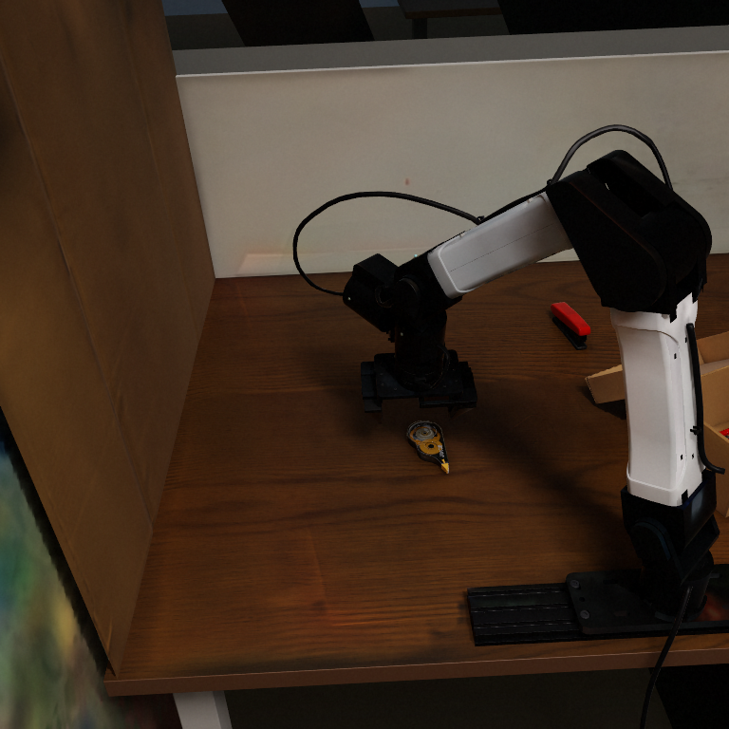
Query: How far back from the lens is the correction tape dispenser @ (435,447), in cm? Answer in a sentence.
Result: Looking through the camera, the correction tape dispenser @ (435,447) is about 106.5 cm away.
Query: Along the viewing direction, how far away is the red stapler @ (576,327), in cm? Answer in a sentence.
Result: From the viewpoint of this photo, the red stapler @ (576,327) is 124.2 cm away.
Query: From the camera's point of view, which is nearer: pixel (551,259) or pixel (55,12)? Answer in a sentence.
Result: Checking pixel (551,259) against pixel (55,12), the one with less depth is pixel (55,12).
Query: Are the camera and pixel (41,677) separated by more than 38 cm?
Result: Yep.
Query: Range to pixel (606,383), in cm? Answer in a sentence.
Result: From the lens, pixel (606,383) is about 110.1 cm away.
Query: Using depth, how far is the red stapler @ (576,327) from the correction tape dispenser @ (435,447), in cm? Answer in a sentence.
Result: The estimated distance from the correction tape dispenser @ (435,447) to the red stapler @ (576,327) is 33.2 cm.
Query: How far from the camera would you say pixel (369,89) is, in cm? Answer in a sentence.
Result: From the lens, pixel (369,89) is about 130.1 cm away.
